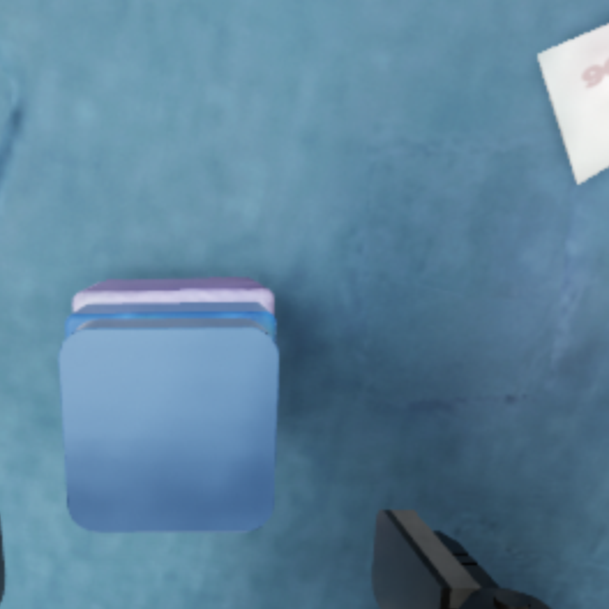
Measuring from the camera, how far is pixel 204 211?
0.946 ft

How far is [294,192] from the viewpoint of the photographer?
0.295 meters

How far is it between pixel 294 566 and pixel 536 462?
0.127 meters

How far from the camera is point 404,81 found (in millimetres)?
300

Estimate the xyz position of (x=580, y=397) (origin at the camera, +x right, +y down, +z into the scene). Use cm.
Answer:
(12.3, 4.9, 32.8)

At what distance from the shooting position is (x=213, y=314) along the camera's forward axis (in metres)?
0.190

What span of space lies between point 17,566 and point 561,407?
27.7cm

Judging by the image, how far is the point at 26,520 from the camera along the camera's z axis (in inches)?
11.16

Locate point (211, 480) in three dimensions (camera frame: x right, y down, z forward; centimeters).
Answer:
(-2.7, 5.1, 17.4)

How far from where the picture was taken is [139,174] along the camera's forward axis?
282 mm

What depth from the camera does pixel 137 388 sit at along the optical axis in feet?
0.550

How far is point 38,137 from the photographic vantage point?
27.2 cm
